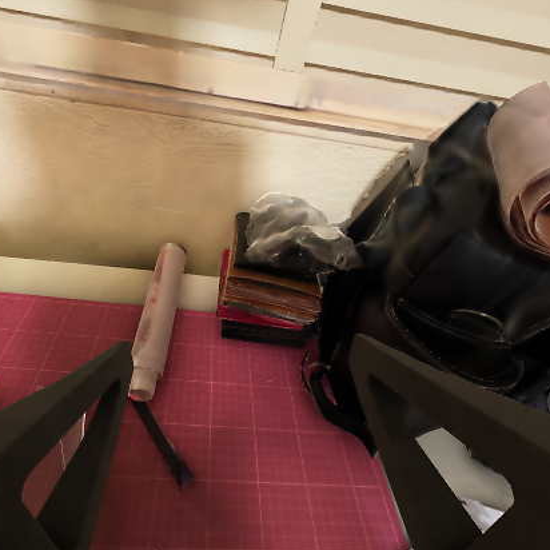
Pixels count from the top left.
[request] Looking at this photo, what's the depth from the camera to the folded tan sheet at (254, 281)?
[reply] Approximately 32.3 cm.
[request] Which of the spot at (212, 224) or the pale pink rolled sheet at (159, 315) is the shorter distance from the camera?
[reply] It looks like the pale pink rolled sheet at (159, 315) is nearer.
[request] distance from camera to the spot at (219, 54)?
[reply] Close to 30.2 cm.
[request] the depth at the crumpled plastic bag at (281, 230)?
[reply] It's 33.3 cm away.
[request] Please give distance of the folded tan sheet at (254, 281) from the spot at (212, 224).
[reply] Straight line: 17.3 cm.
